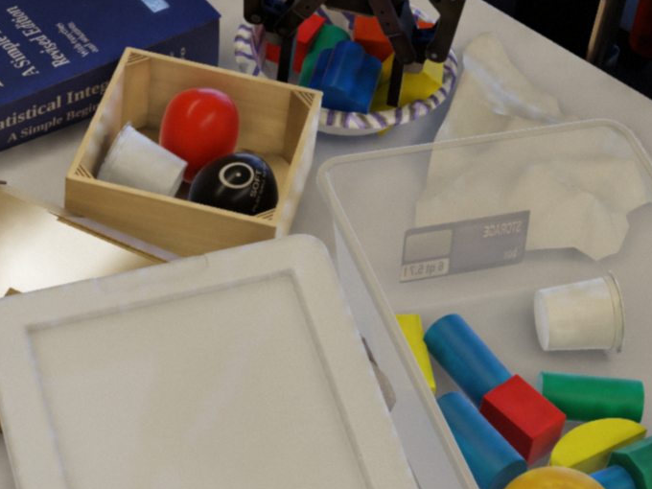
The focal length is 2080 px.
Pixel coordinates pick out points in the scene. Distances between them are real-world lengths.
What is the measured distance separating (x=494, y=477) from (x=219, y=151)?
289 millimetres

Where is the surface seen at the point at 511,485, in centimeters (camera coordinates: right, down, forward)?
(10.3, 13.4, 115.7)

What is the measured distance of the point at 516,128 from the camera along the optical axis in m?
1.369

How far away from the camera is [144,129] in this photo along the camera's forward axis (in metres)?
1.371

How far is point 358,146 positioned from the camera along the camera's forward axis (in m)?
1.391

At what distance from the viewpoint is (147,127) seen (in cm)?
137.4

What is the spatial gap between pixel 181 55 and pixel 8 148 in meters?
0.136

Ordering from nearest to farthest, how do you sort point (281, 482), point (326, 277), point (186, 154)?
point (281, 482)
point (326, 277)
point (186, 154)

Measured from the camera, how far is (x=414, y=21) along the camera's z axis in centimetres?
132.5

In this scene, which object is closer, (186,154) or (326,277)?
(326,277)

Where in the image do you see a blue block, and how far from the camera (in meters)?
(342, 62), 1.348 meters

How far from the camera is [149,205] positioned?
124.5 centimetres

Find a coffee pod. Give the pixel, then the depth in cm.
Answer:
[594,323], 124.9 cm

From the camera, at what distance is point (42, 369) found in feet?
3.772

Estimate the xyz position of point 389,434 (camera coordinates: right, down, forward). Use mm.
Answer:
(35, 103, 1129)

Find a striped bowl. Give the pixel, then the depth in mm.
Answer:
(343, 124), 1348 mm

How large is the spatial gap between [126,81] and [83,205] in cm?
11.5

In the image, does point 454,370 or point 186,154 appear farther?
point 186,154

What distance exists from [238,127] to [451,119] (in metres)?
0.154

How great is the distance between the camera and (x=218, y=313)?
3.865 ft
